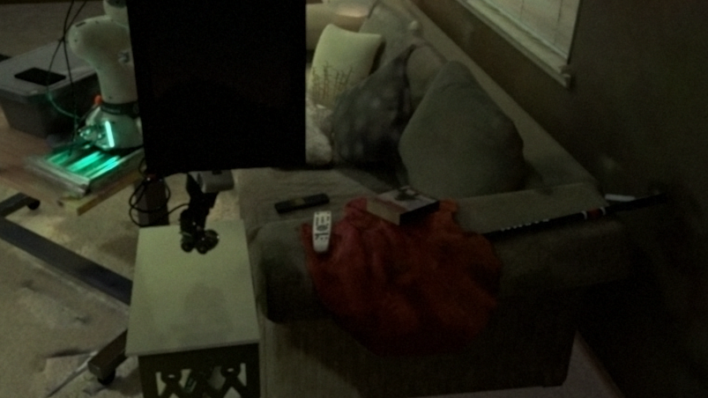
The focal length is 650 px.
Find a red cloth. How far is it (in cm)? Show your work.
Position in the image: (423, 292)
Edges: (313, 276), (499, 276)
Span in pixels = 499 - 313 = 186 px
Physical span ≈ 47.3 cm
Depth = focal length * physical span / span in pixels = 650 * 47.3 / 186 = 165.3 cm
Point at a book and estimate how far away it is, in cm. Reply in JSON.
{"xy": [390, 210], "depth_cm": 161.8}
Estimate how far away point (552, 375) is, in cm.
203.0
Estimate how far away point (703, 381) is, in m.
1.656
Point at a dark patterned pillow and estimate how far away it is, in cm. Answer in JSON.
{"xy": [384, 121], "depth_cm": 244.2}
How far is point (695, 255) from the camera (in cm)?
166.2
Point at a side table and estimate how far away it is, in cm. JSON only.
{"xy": [197, 303], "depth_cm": 137.1}
